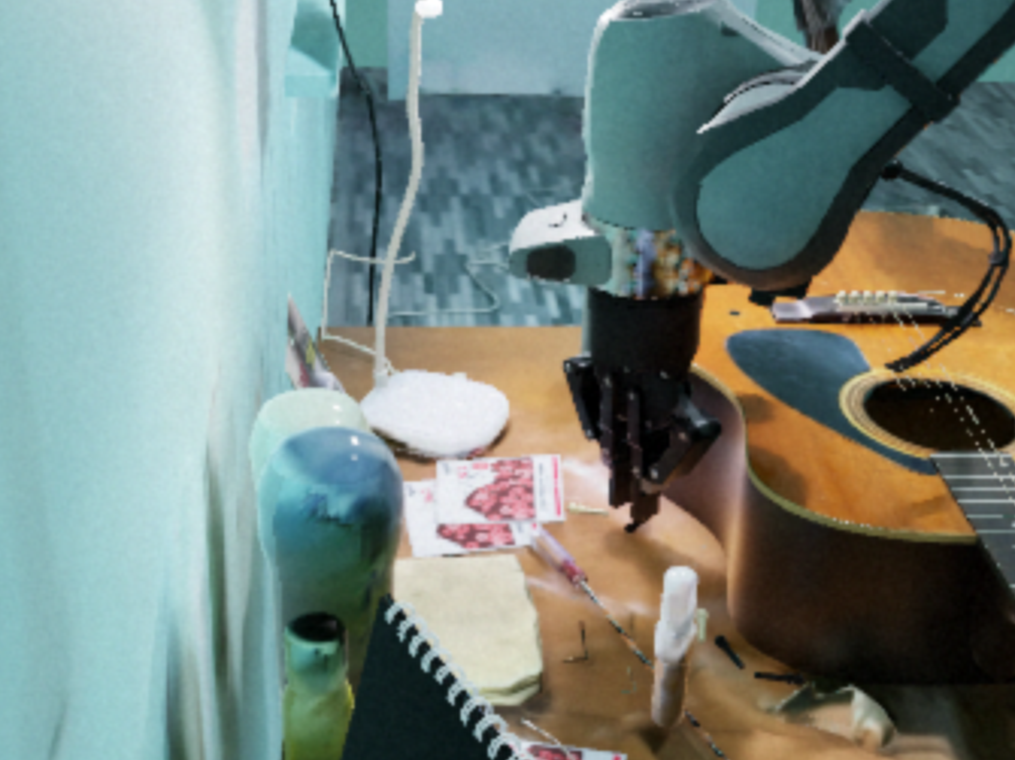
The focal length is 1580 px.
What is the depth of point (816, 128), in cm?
80.4
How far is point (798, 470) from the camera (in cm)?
96.5
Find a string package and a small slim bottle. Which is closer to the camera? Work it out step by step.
String package: pixel (471, 492), depth ~ 113.8 cm
Small slim bottle: pixel (674, 664), depth ~ 89.8 cm
Comparison: 89.8 < 113.8
Answer: small slim bottle
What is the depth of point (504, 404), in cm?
122.3
